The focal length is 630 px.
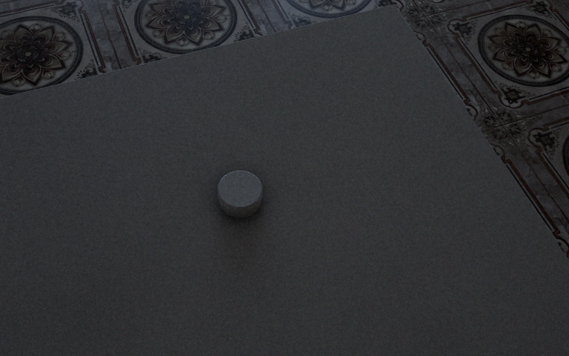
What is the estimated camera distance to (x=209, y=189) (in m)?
0.494

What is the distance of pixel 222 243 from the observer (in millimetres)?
469

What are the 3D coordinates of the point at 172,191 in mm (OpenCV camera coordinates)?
(-87, 11, 491)

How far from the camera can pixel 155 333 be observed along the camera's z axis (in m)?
0.429

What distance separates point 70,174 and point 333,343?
240 mm

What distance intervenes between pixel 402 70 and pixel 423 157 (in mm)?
97

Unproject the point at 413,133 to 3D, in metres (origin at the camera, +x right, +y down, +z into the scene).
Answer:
(0.110, -0.038, 0.536)

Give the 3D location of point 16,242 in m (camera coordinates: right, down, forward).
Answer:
(-0.195, 0.047, 0.460)

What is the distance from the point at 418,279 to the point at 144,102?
0.269 metres

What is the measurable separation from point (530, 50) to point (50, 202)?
149.4cm

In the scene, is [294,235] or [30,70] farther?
[30,70]

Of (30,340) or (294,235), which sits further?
(294,235)

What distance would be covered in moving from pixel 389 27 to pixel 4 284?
403 mm

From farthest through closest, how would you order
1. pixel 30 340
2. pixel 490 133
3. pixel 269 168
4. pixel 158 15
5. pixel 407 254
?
pixel 158 15
pixel 490 133
pixel 269 168
pixel 407 254
pixel 30 340

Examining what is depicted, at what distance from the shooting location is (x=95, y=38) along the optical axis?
1604 millimetres

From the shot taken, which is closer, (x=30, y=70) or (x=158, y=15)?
(x=30, y=70)

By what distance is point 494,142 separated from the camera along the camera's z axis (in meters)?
1.496

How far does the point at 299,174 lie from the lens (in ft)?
1.661

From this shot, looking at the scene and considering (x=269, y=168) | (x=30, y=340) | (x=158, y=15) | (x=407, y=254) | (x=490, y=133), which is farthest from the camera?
(x=158, y=15)

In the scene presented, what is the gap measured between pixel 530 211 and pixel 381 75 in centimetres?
17.6

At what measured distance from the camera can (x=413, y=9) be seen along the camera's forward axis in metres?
1.733

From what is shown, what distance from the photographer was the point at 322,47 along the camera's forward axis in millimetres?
585

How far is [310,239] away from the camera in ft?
1.557
